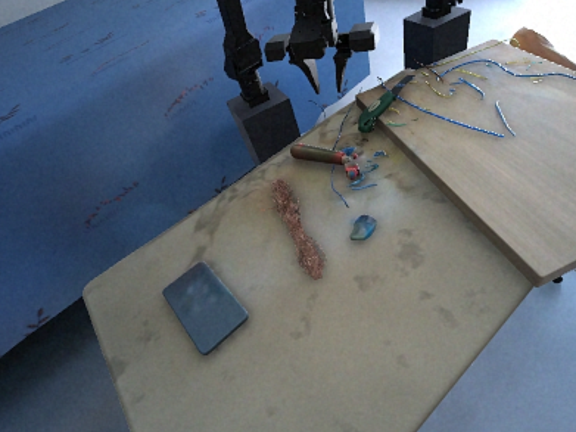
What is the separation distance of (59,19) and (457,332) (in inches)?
71.72

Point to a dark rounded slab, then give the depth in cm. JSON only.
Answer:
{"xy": [192, 295], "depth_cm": 55.6}

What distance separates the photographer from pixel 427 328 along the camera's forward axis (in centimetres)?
41.7

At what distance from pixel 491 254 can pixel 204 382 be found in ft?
1.46

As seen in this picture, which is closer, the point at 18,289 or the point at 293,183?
the point at 293,183

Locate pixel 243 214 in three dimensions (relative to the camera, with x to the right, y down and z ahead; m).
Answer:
(-0.084, -0.002, 0.668)

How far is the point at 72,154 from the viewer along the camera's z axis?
851 millimetres

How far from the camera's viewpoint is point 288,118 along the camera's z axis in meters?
0.92

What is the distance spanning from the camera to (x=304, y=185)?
26.59 inches

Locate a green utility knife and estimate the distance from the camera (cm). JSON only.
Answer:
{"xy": [382, 105], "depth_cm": 70.7}

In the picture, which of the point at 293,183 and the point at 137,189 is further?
the point at 137,189

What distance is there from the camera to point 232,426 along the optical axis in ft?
1.36

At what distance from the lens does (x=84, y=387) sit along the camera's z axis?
40.79 inches

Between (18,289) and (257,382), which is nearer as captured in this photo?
(257,382)

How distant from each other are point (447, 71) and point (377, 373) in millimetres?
690

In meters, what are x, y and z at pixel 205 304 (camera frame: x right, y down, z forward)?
(-0.127, 0.140, 0.536)

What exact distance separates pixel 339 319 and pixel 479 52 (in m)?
0.74

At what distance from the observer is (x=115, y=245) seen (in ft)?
3.32

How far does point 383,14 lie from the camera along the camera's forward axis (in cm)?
234.8
